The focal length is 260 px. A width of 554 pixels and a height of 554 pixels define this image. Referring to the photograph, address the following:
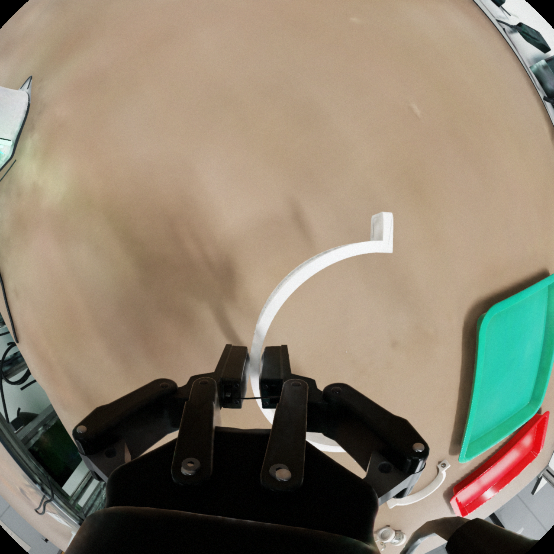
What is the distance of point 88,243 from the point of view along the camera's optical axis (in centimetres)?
27.3

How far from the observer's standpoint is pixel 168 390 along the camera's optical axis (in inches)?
4.09

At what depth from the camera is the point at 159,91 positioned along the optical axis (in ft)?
0.806

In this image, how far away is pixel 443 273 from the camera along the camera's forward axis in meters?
0.284

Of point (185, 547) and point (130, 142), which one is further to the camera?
point (130, 142)

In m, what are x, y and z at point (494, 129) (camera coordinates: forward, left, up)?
(0.252, -0.345, 0.233)

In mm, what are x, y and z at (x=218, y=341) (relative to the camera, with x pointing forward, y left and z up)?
(292, 69, -77)

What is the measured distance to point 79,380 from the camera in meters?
0.302

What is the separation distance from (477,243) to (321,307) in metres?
0.242

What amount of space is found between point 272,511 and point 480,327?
348mm

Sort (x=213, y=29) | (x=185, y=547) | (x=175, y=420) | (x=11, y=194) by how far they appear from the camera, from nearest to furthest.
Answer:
(x=185, y=547) < (x=175, y=420) < (x=213, y=29) < (x=11, y=194)

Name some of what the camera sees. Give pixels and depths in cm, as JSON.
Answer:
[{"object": "large white pipe clamp", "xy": [281, 291], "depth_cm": 14.8}, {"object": "green tray", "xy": [502, 332], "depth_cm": 29.5}, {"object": "red tray", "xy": [472, 489], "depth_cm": 36.5}, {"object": "silver valve", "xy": [397, 539], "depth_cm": 34.5}]

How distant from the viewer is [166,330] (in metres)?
0.290

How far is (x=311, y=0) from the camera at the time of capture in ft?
0.728

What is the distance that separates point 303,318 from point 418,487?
0.479 meters

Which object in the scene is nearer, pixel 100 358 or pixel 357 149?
pixel 357 149

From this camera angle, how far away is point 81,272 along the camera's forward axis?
0.912 feet

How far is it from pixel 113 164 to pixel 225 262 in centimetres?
19.9
